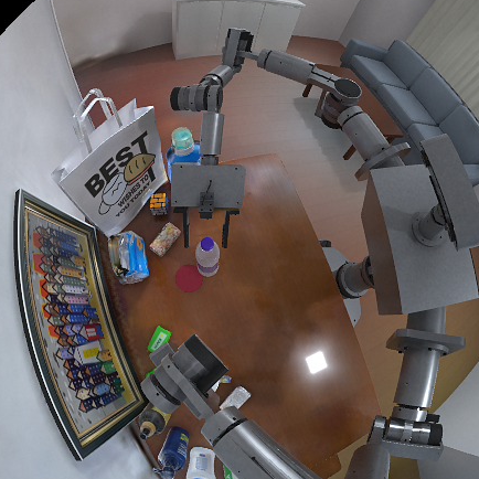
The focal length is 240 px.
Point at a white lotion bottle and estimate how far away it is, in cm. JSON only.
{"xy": [204, 466], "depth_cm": 49.2}
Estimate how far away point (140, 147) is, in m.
0.544
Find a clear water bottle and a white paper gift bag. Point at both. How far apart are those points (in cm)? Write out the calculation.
Clear water bottle: pixel (208, 268), depth ≈ 63.5 cm
White paper gift bag: pixel (104, 181), depth ≈ 50.6 cm
Gap across the image ≈ 34.8 cm
Depth gap = 63.5 − 50.6 = 12.9 cm
Straight-line distance = √(gap across the image² + depth gap²) = √(34.8² + 12.9²) = 37.1 cm
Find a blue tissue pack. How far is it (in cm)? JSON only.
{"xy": [126, 254], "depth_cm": 61.8}
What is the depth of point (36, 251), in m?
0.393
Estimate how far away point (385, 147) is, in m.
0.490
